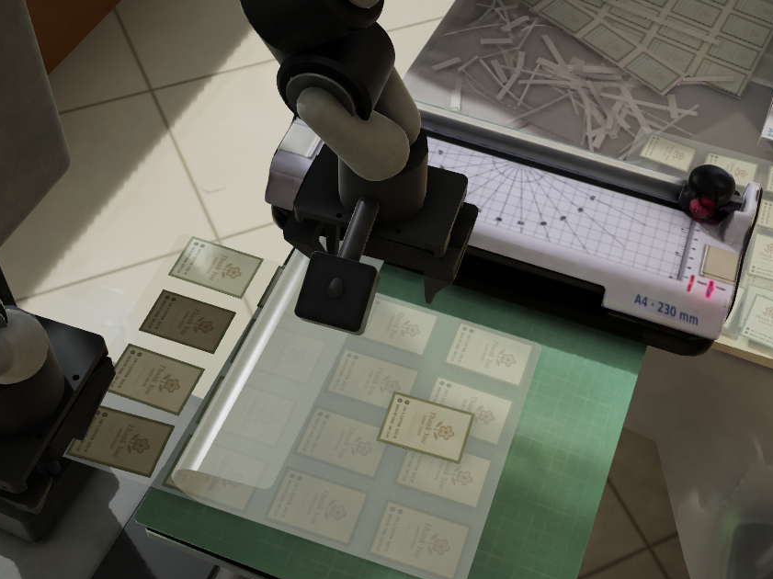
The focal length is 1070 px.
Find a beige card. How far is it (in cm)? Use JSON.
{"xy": [126, 437], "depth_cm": 78.1}
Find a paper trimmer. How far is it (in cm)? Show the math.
Position in the image: (586, 229)
Edge pixels: (552, 315), (587, 149)
Span in the image = sqrt((587 - 552)^2 + (315 - 149)^2) = 170 px
Actual span: about 14.0 cm
Depth = focal length * actual span / span in the image = 1070 * 14.0 / 170 = 88.1 cm
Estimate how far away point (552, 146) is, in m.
0.887
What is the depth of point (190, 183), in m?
2.179
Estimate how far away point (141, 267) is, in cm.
204.5
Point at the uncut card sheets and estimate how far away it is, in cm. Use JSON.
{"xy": [739, 45], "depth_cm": 150.2}
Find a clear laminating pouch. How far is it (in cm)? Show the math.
Position in the image: (285, 384)
Edge pixels: (118, 332), (504, 463)
Span in the image = sqrt((504 - 118)^2 + (463 - 332)^2) = 408 px
Actual span: about 31.7 cm
Depth = focal length * actual span / span in the image = 1070 * 31.7 / 408 = 83.1 cm
